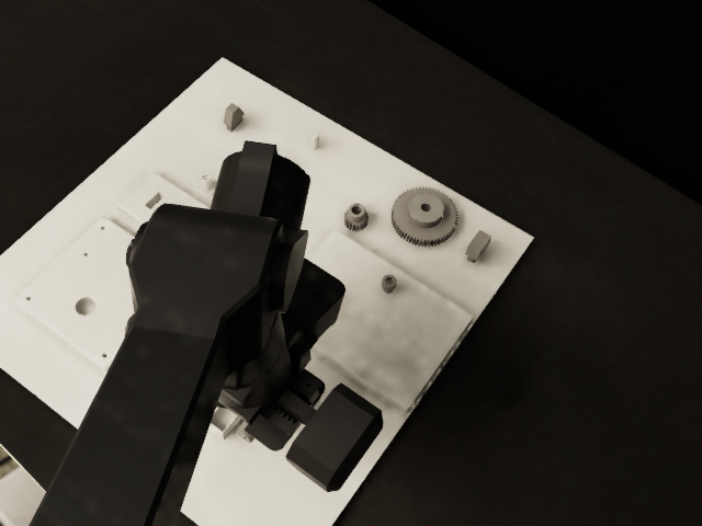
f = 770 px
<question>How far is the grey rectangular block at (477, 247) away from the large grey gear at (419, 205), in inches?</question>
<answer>2.7</answer>
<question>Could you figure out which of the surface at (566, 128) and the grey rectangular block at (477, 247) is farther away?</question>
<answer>surface at (566, 128)</answer>
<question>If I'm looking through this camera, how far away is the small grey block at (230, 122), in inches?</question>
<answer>30.1</answer>
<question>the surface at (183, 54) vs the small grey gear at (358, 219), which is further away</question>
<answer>surface at (183, 54)</answer>
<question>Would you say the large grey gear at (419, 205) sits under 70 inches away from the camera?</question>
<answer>yes</answer>
